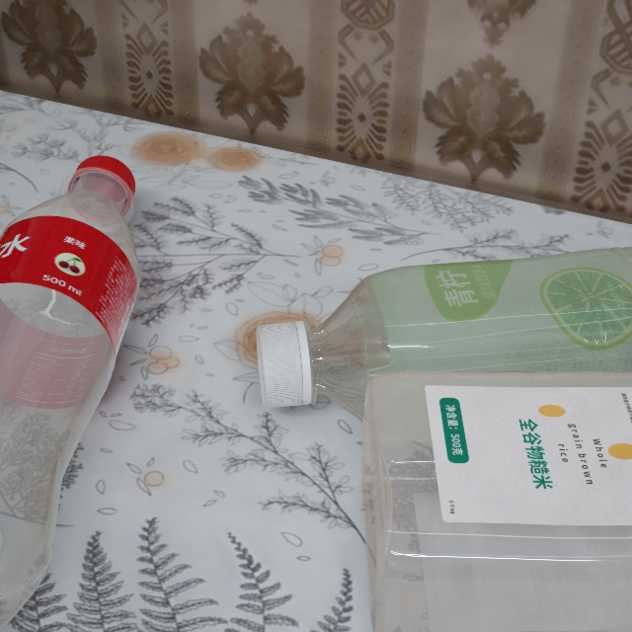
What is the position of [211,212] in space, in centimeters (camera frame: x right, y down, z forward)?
(-5.4, -5.3, 51.6)

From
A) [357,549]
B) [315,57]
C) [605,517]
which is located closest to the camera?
[605,517]

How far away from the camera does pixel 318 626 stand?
0.325 meters

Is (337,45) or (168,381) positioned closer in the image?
(168,381)

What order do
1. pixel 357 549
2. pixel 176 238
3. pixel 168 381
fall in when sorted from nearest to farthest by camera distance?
pixel 357 549 → pixel 168 381 → pixel 176 238

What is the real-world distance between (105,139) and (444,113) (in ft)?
0.636

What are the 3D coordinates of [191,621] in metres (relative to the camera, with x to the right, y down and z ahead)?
(-0.041, 0.099, 0.325)

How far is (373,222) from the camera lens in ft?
1.676

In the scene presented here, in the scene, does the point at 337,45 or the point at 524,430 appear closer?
the point at 524,430

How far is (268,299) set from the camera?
1.507 ft

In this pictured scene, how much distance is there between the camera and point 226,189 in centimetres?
53.4

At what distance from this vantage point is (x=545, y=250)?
0.494m

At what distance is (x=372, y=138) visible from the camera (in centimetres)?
58.9

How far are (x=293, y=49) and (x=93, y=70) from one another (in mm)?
144

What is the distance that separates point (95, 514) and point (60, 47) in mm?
378

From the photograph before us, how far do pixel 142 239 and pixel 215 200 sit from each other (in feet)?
0.162

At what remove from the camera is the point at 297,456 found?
0.383 meters

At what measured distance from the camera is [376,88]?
569 millimetres

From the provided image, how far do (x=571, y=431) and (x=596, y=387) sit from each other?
0.024 m

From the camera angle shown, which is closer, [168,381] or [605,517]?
[605,517]

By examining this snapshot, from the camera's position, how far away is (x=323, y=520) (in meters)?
0.359

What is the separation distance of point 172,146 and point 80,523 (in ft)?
0.894

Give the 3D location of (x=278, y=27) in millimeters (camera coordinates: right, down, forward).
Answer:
(-21, -165, 571)
